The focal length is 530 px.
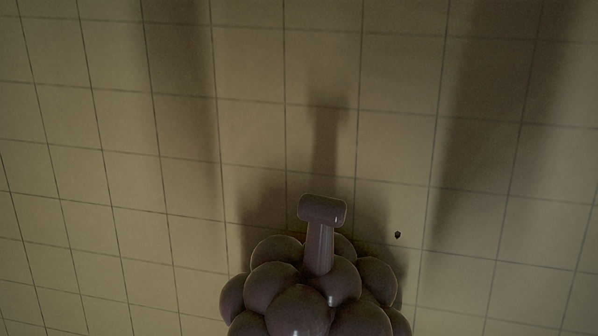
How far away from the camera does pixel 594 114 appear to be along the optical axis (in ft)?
0.52

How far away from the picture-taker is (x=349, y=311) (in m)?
0.16

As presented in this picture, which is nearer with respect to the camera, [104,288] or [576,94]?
[576,94]

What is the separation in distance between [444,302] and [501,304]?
20 millimetres

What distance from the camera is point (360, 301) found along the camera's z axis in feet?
0.54

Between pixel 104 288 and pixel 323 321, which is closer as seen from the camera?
pixel 323 321

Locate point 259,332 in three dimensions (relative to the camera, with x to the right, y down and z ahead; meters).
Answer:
(-0.012, 0.049, 0.160)

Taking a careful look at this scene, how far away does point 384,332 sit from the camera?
159mm

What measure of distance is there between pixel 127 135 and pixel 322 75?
0.08 meters

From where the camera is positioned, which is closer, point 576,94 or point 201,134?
point 576,94

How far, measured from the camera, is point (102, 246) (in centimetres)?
23.3

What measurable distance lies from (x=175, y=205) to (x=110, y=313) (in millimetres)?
75

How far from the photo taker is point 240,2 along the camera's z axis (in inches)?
6.77

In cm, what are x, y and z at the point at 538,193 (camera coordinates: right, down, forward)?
(7.7, 0.8, 17.2)

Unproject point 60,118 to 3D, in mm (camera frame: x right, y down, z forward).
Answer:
(-94, -20, 210)

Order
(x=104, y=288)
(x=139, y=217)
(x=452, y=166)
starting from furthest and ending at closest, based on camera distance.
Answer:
(x=104, y=288)
(x=139, y=217)
(x=452, y=166)

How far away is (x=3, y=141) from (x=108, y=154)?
50mm

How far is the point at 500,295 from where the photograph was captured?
0.19 m

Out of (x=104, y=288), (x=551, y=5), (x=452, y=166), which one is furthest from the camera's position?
(x=104, y=288)

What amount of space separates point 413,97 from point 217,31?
0.224 feet

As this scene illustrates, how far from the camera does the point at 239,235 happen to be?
21.1 centimetres

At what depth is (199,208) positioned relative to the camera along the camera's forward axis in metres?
0.21

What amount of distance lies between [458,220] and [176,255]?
11.5 centimetres
